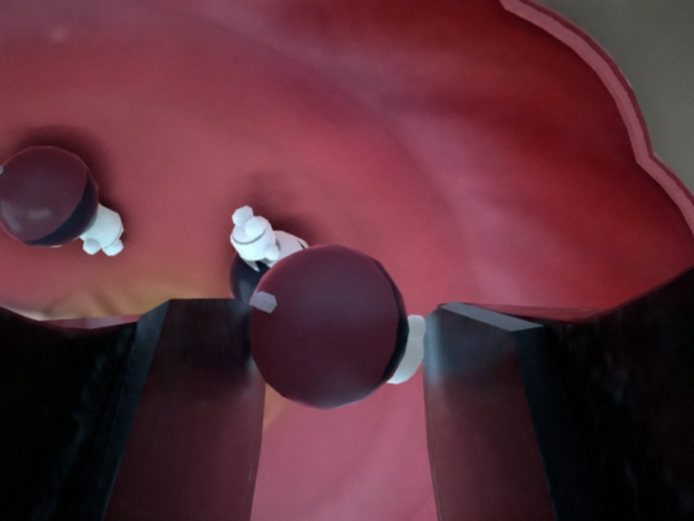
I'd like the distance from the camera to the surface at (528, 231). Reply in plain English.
Maybe 0.158m.
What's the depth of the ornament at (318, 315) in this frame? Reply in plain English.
I'd estimate 0.090m.
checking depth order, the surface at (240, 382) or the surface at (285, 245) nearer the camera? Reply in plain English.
The nearer one is the surface at (240, 382).
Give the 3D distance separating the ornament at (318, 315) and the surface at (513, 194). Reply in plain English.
It comes to 0.076m.
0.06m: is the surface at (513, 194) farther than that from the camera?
Yes
